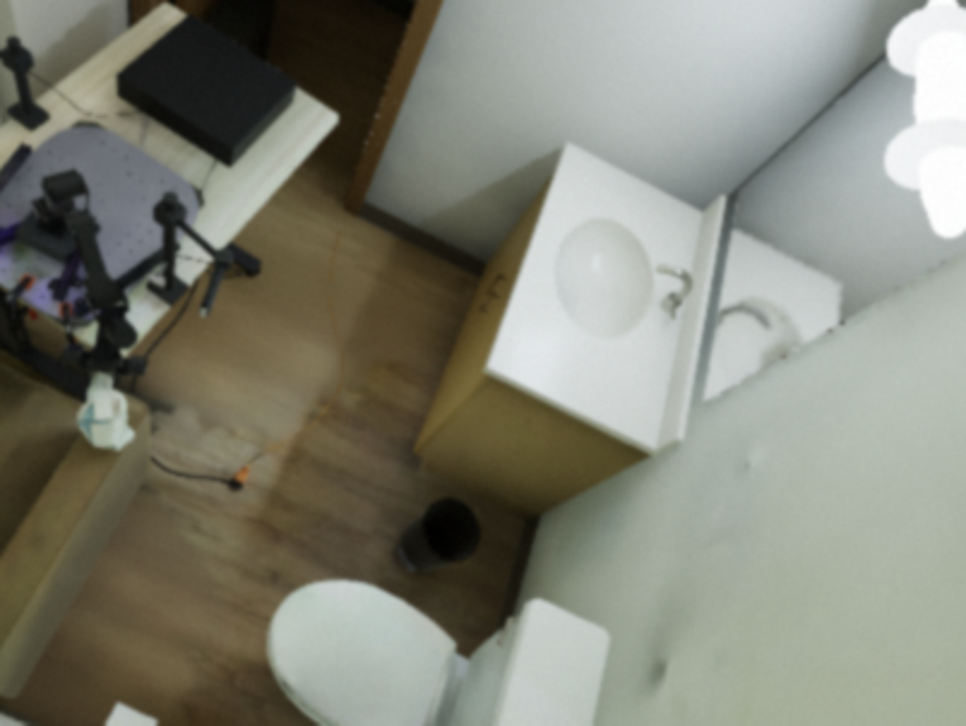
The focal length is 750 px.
Tell me if the black waste bin would slide into a 1.1 feet opening without touching the sides. Yes or no?

yes

Which is closer to the camera if you compare the black waste bin and the toilet @ <315, 655>?

the toilet

